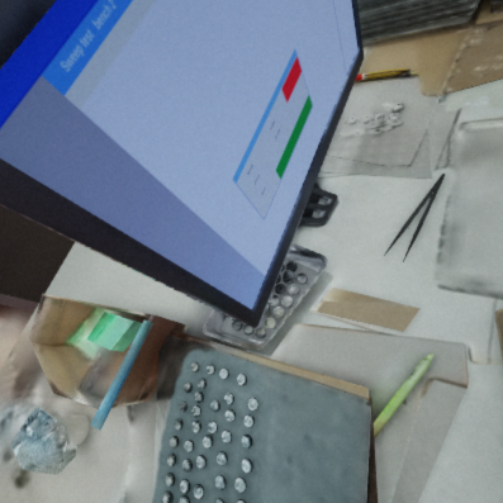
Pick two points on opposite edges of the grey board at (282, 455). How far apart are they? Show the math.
Actual size ≈ 25.5 cm
Opposite edges: (154, 455), (375, 455)
Size in pixels = 375 - 154 = 221 px
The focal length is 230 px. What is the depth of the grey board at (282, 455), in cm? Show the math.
Distance from the camera = focal length * actual size / size in pixels = 230 * 25.5 / 221 = 26.5 cm
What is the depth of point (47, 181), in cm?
11.1
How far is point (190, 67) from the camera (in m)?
0.15
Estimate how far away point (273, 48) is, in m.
0.21
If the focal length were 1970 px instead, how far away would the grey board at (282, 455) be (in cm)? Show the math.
Distance from the camera = focal length * actual size / size in pixels = 1970 * 25.5 / 221 = 227.3 cm
